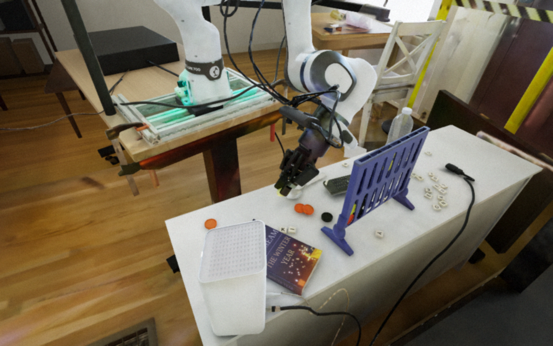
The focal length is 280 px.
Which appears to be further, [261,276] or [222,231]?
[222,231]

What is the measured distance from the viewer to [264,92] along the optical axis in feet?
3.453

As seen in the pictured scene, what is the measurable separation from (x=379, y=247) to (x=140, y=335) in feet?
3.358

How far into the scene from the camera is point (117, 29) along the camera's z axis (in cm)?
152.5

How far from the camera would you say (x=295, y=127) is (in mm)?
2390

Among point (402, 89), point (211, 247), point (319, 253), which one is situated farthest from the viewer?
point (402, 89)

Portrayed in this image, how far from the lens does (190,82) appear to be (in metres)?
0.876

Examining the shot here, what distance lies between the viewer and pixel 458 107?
4.993 ft

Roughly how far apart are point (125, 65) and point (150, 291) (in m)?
1.026

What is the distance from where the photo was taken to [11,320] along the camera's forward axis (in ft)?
3.652

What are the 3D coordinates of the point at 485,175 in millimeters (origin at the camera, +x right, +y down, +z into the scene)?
(703, 10, 929)

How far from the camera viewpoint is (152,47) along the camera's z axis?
1.302 meters

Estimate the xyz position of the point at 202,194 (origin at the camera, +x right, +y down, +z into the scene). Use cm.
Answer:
(-45.8, 13.5, 170.7)

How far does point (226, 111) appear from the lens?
94.3 centimetres

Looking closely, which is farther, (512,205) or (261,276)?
(512,205)

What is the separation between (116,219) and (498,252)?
197.5cm

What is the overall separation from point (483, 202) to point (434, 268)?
1.122 feet
